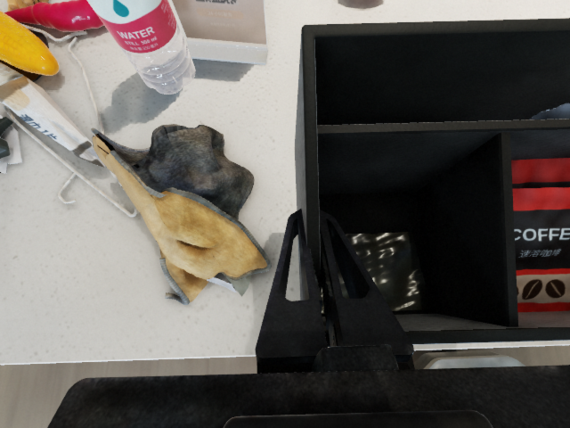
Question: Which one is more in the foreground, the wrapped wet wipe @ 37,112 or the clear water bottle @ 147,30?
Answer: the clear water bottle

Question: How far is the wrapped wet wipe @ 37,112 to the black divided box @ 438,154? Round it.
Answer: 37 cm

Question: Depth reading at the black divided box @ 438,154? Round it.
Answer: 12 cm

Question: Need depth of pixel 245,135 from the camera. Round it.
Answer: 30 cm

